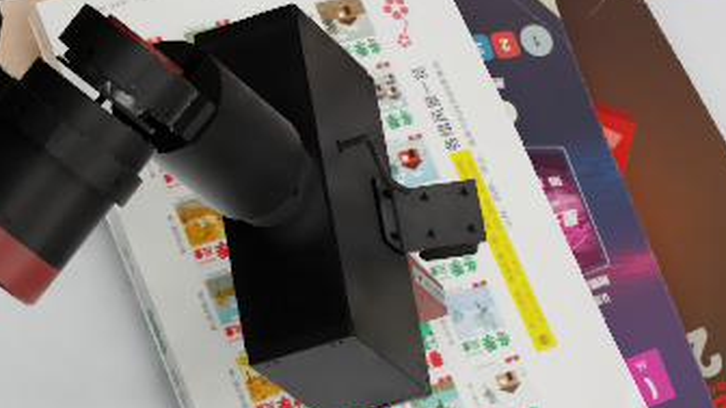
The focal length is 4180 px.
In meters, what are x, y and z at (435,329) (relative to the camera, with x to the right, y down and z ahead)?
(0.030, 0.053, 1.759)

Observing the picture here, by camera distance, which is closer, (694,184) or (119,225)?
(119,225)

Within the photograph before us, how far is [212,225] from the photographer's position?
174.8cm

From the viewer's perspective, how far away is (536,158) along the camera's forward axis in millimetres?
1851

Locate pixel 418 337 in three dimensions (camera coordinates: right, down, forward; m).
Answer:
(0.022, 0.053, 1.641)

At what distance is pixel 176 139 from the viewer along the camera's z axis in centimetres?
149.7

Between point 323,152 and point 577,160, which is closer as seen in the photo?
point 323,152

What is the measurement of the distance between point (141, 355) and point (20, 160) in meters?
0.303

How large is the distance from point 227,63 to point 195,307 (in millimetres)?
154

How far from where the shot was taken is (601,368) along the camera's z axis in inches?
69.67

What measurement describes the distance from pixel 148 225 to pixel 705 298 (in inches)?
11.08

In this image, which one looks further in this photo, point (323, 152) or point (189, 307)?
point (189, 307)

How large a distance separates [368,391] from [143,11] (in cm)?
23.8

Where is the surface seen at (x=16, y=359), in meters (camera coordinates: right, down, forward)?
(-0.142, 0.064, 1.710)

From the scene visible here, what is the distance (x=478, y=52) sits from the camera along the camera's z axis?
182.2 centimetres

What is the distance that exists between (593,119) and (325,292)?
0.331 meters

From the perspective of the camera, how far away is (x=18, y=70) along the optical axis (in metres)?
1.800

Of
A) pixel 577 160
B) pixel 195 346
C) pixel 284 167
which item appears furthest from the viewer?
pixel 577 160

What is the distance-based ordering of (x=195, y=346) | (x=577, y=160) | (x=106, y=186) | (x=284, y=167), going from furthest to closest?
(x=577, y=160) → (x=195, y=346) → (x=284, y=167) → (x=106, y=186)

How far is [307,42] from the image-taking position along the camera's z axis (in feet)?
5.299

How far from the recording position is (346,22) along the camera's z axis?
1809mm

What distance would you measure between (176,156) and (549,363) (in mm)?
315

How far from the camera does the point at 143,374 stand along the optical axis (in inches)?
68.32
